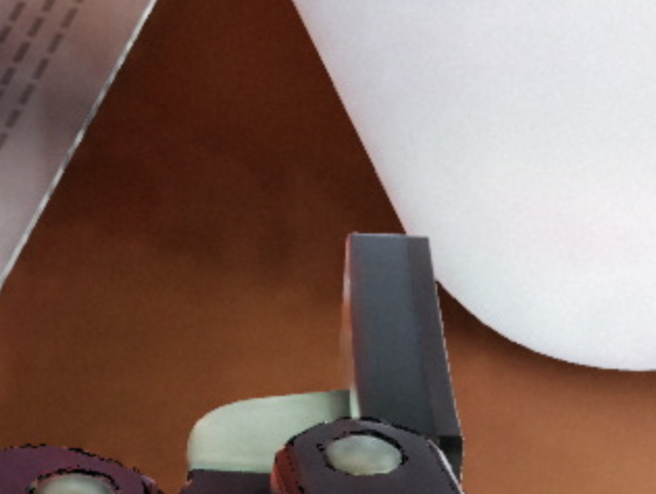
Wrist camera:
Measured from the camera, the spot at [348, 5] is 9.5 inches away.
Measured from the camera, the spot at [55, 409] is 13.4 inches away.
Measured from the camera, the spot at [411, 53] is 9.6 inches away.
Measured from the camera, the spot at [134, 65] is 14.8 inches away.
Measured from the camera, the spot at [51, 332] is 13.7 inches away.
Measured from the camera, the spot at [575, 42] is 9.1 inches away.
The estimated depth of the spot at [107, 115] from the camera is 14.6 inches.
